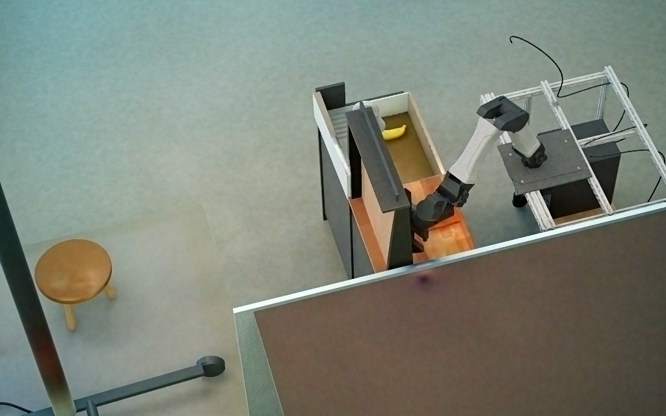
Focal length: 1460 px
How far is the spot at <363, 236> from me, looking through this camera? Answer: 4.22 meters.
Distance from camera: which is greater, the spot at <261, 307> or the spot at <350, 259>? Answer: The spot at <350, 259>.
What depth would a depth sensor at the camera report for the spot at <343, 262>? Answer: 4.76 meters.
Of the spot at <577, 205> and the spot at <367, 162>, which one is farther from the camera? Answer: The spot at <577, 205>.
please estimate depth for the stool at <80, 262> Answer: 4.63 meters.
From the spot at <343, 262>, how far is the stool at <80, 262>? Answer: 0.84 meters.
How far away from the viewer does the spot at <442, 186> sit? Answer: 4.02 meters.
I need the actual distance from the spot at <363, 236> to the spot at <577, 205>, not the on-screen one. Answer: 0.84 meters.
